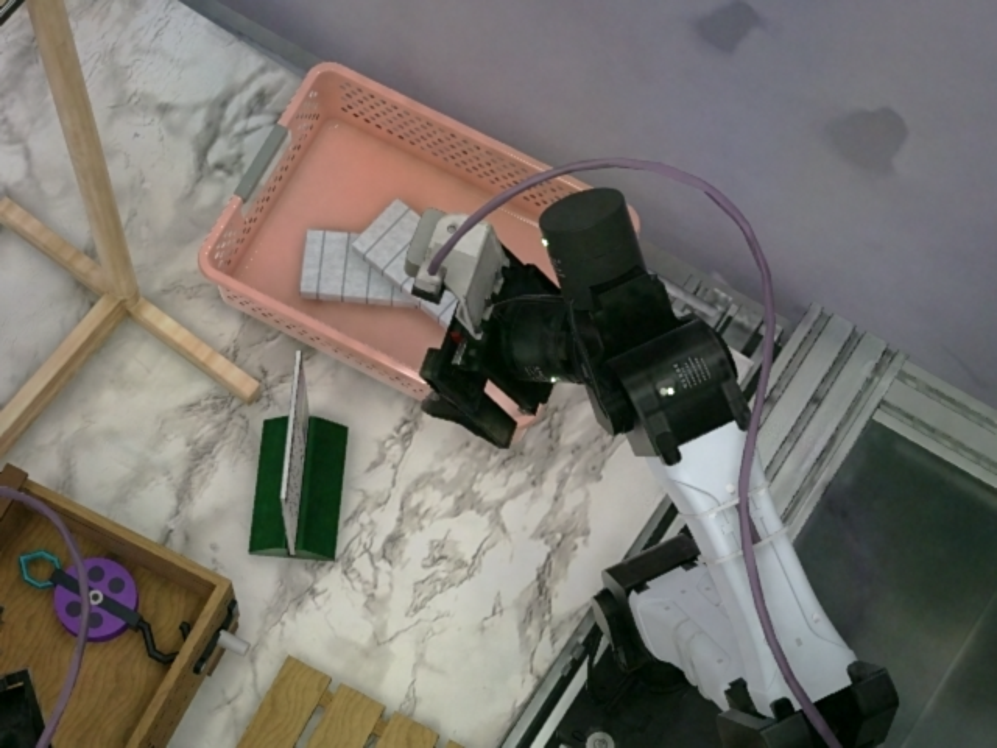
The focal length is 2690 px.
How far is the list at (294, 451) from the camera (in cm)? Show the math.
Physical size ~ 12.2 cm
Edge pixels: (286, 532), (303, 371)
Apparent size = sqrt((303 - 286)**2 + (532 - 371)**2) = 162 px
Depth = focal length * physical size / apparent size = 2690 * 12.2 / 162 = 202.6 cm
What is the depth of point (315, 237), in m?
2.180
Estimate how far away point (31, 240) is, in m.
2.180
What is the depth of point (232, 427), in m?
2.146
